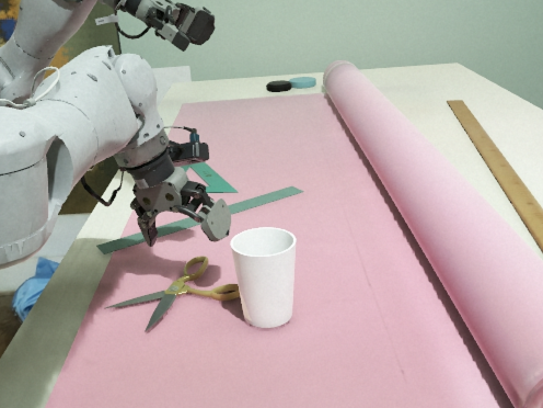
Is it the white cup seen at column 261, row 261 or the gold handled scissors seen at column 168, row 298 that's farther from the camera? the gold handled scissors
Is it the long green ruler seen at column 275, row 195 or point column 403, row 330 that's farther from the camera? the long green ruler seen at column 275, row 195
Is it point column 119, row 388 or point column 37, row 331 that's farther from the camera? point column 37, row 331
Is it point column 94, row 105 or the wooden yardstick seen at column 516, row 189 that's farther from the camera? the wooden yardstick seen at column 516, row 189
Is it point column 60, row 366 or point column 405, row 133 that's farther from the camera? point column 405, row 133
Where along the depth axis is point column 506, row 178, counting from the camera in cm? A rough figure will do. 122 centimeters
